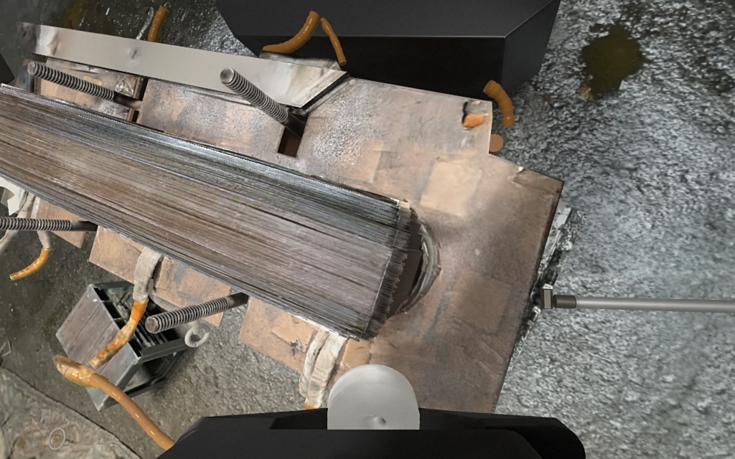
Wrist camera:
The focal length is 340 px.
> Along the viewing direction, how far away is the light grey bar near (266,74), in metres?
That's 0.291 m.
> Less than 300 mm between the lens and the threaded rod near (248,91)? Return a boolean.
True
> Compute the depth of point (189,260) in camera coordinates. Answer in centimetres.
Depth: 23.4 cm.
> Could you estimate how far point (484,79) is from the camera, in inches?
Roughly 23.8 in.
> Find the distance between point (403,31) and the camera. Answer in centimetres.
Around 53.1 cm.
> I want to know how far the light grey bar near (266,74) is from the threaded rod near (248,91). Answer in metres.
Estimated: 0.080 m.
